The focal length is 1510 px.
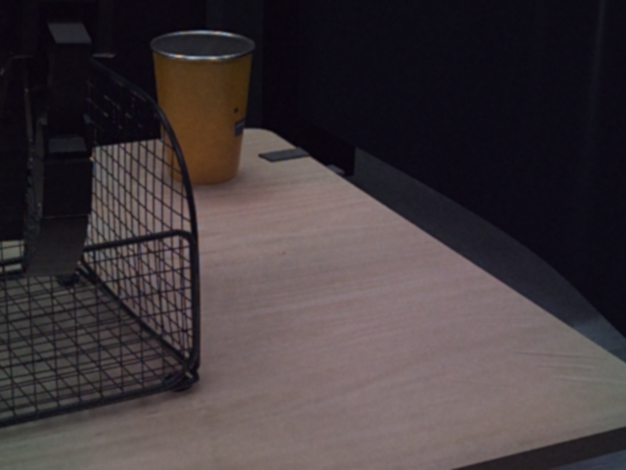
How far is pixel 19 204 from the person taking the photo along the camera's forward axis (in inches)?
32.59

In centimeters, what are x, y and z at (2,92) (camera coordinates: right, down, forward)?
(-16.5, -7.5, 79.7)

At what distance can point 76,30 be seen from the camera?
0.74 m

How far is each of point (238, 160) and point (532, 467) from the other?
477 mm

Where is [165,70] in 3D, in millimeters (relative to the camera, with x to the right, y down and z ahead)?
(-117, -131, 1196)

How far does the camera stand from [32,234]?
765 mm

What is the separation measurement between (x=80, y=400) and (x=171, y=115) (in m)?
0.41

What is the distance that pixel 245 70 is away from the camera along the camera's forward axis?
1.21 metres

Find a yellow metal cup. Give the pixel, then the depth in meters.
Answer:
[191,83], 1.190 meters

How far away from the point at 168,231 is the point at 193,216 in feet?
0.06

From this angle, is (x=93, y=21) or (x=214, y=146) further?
(x=214, y=146)

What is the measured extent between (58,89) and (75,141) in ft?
0.09

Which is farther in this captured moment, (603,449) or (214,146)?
(214,146)

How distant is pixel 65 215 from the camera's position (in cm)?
75.8

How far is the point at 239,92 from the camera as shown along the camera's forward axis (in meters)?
1.21

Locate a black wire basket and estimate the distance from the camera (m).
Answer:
(181,381), 0.885 m

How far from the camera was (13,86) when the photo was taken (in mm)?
799

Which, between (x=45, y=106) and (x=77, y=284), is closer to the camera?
(x=45, y=106)

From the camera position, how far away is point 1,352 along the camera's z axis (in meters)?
0.92
